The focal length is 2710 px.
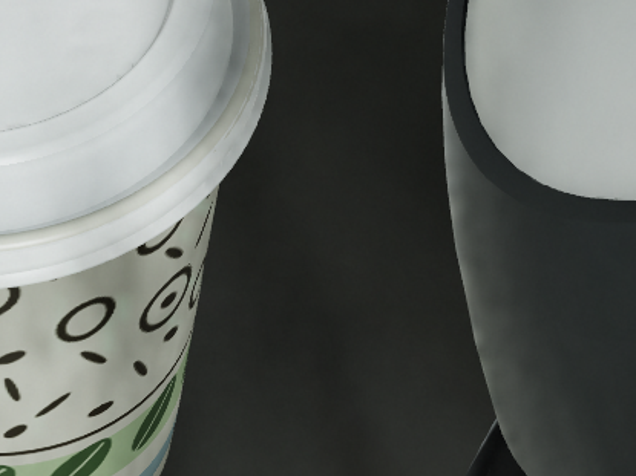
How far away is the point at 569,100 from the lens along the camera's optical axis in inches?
8.27

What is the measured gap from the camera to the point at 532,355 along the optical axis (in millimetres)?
218

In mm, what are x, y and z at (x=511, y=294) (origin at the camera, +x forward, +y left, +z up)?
(218, -16, -5)

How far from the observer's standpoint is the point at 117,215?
40.0cm

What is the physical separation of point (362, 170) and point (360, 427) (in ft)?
0.205

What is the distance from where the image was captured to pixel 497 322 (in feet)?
0.732

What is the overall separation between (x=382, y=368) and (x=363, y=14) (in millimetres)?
91

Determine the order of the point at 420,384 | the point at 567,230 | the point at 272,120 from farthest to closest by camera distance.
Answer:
the point at 272,120 → the point at 420,384 → the point at 567,230

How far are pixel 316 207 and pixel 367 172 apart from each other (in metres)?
0.014

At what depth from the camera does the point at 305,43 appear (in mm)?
572

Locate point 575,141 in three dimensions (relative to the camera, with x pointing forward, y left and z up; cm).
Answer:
(20.9, -2.0, 0.7)

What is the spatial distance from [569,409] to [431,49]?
1.183 feet

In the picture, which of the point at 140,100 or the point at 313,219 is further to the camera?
the point at 313,219

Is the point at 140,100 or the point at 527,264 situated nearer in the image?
the point at 527,264

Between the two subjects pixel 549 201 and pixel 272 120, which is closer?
pixel 549 201

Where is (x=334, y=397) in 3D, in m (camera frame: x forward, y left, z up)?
(0.518, -0.003, -0.030)

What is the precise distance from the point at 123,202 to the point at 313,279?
0.137 m

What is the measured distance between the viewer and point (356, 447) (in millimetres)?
511

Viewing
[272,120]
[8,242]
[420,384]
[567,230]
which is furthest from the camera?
[272,120]

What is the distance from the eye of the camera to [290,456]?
509mm

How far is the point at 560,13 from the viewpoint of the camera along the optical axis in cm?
21.3

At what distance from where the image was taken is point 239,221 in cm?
54.3
